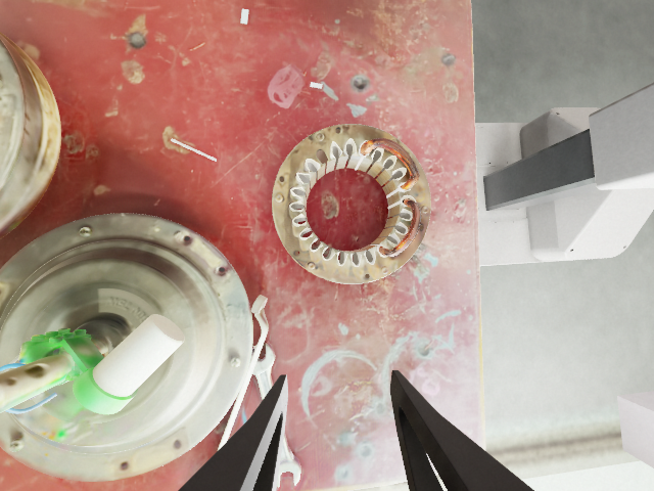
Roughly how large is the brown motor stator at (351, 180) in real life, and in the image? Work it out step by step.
Actual size ~ 14.4 cm
Opposite edges: (351, 124), (351, 284)
Size in pixels = 284 - 124 = 160 px
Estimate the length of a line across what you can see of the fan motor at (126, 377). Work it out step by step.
Actual size ~ 20.5 cm
Opposite edges: (126, 212), (126, 477)
Size in pixels = 477 - 212 = 265 px
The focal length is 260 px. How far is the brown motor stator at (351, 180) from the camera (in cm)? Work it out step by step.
Depth = focal length * actual size / size in pixels = 260 * 14.4 / 160 = 23.4 cm
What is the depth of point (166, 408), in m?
0.187
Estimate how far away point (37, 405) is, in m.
0.161
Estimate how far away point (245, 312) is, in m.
0.219
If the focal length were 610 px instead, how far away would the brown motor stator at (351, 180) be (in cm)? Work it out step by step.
Depth = focal length * actual size / size in pixels = 610 * 14.4 / 160 = 54.9 cm
